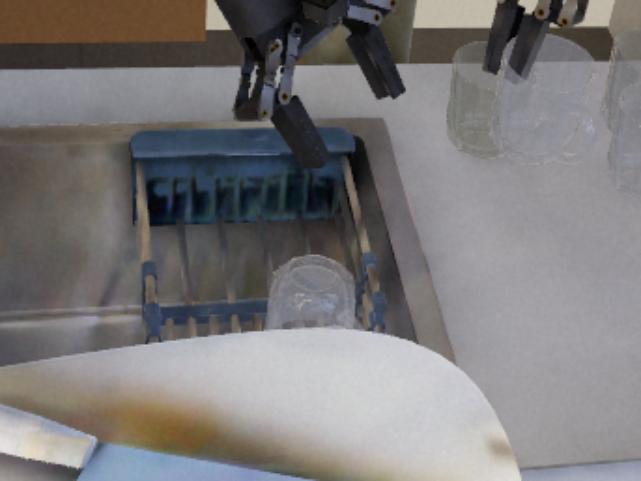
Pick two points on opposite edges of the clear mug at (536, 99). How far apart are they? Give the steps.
True size ≈ 7.4 cm
Endpoints: (493, 99), (588, 99)
Apparent size = 588 − 493 = 95 px
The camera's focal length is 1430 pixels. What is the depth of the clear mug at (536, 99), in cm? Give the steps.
Distance from the camera = focal length × true size ÷ apparent size = 1430 × 7.4 ÷ 95 = 111.4 cm
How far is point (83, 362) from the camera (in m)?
0.704
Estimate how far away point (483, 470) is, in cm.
68.8
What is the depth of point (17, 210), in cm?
126.0
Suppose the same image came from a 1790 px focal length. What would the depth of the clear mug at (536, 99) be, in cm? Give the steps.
Distance from the camera = focal length × true size ÷ apparent size = 1790 × 7.4 ÷ 95 = 139.4 cm
